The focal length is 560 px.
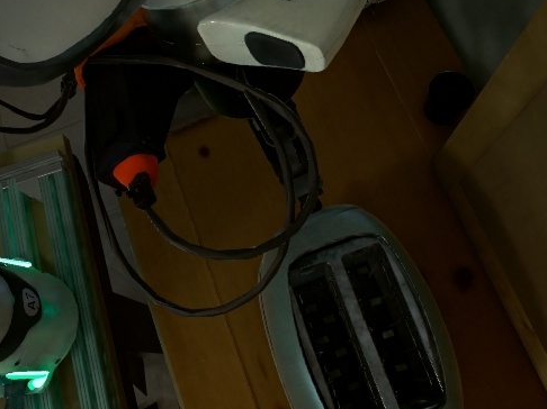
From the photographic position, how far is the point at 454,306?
2.148 ft

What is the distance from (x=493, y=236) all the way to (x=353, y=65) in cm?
29.6

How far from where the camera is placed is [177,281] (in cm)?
68.3

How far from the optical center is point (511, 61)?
0.474 meters

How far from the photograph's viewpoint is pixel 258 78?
0.337 metres

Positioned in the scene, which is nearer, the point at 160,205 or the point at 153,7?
the point at 153,7

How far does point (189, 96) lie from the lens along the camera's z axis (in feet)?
2.447

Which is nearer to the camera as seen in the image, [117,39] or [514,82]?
[117,39]

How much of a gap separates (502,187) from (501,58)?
20.8 centimetres

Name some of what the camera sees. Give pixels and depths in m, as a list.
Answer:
- black cylinder (446, 100): 0.682 m

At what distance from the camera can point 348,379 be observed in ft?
1.909

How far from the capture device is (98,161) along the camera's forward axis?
0.317 m

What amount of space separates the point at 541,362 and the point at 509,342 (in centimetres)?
4.0

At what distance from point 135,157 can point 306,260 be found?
0.238 metres

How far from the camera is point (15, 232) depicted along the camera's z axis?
81.8cm

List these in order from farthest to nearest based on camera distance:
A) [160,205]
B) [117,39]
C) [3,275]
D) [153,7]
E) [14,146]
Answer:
[14,146] → [160,205] → [3,275] → [117,39] → [153,7]

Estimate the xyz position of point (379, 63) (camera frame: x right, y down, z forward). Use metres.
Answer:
(0.144, -0.191, 0.753)

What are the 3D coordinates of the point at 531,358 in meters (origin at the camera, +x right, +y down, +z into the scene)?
(0.291, 0.174, 0.630)
